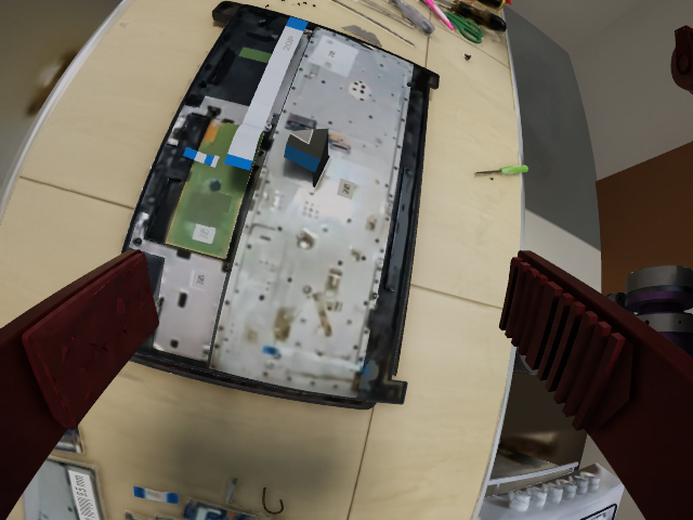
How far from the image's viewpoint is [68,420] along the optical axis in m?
0.04

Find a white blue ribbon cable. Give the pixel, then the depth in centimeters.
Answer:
(171, 497), 21.1 centimeters

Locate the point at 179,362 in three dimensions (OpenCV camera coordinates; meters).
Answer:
(-0.124, 0.076, 0.221)

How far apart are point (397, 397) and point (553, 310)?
23.8cm

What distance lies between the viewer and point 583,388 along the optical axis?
0.05 meters

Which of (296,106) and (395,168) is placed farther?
(395,168)

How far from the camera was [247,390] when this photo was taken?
9.31 inches

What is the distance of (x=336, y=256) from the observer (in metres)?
0.27

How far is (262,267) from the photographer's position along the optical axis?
25.2cm

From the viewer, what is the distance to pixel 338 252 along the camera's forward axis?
10.77 inches

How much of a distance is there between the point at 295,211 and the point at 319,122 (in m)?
0.09

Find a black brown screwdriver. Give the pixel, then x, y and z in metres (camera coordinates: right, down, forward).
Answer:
[484, 22], at (0.228, -0.393, 0.429)

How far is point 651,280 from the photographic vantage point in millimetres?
326

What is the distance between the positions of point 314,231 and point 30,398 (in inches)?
9.48

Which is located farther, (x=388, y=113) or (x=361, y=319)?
(x=388, y=113)

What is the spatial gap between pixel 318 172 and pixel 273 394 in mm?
184

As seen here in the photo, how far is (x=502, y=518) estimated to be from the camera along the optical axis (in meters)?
0.46

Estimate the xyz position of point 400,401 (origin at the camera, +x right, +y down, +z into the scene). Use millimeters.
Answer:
(46, 122, 272)

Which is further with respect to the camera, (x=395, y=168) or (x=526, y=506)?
(x=526, y=506)

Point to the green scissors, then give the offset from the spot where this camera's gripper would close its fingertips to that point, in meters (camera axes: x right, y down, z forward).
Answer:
[460,26], offset (0.185, -0.376, 0.342)
